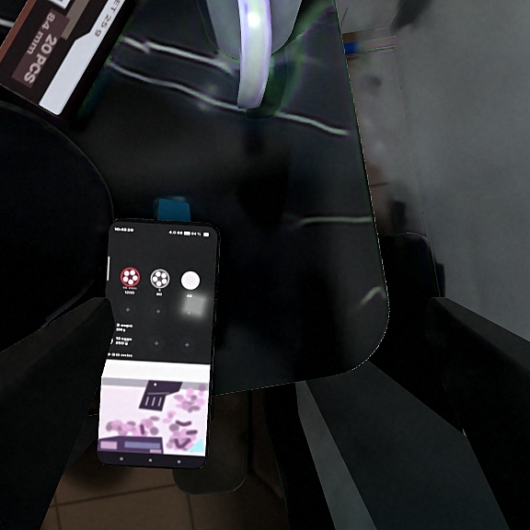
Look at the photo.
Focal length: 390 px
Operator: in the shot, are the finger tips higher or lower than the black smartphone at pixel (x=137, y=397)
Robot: Higher.
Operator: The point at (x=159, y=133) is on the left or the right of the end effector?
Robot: Left.
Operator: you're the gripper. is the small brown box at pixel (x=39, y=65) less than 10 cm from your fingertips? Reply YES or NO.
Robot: NO.
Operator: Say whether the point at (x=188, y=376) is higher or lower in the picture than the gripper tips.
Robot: Lower.
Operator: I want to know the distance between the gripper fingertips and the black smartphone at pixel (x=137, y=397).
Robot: 18.1 cm.
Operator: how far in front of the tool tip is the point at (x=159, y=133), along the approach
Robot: 18.7 cm.
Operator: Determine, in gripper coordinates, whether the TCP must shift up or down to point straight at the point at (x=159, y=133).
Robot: Up.
